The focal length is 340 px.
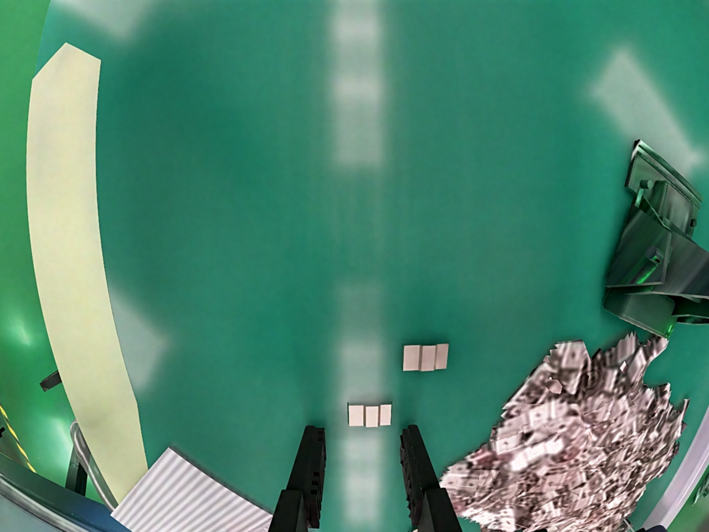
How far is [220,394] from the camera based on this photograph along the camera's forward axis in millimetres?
126

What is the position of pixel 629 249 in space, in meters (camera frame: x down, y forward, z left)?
(-0.006, 0.103, -0.106)

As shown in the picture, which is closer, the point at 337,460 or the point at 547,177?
the point at 547,177

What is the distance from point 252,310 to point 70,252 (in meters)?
0.090

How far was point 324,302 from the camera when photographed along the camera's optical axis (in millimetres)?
118

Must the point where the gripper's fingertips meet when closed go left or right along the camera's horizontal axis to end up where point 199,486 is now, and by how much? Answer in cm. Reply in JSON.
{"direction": "left", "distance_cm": 8.0}

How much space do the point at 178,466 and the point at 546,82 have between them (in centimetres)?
23.0

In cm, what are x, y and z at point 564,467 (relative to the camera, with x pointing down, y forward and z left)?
(9.9, 12.6, -10.3)

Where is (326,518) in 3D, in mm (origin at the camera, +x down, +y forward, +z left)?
(129, 142, 14)

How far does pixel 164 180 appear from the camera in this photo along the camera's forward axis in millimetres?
109

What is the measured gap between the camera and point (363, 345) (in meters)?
0.121

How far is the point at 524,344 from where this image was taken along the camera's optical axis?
0.121 m

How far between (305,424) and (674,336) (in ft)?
0.622

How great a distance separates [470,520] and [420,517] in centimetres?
9.5

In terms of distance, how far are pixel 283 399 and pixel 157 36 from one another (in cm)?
15.2

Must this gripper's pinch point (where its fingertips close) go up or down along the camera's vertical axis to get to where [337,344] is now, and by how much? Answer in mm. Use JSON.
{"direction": "up", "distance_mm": 40}

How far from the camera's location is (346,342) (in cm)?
12.1

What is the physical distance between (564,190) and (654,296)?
0.196ft

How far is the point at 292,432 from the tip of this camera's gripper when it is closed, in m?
0.030

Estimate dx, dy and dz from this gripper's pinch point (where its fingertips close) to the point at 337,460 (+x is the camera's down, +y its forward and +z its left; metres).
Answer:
(0.016, 0.012, 0.010)

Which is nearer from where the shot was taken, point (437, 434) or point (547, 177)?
point (547, 177)

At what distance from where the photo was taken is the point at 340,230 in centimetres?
11.3

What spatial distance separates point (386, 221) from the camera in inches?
4.41

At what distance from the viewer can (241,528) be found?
0.142 m
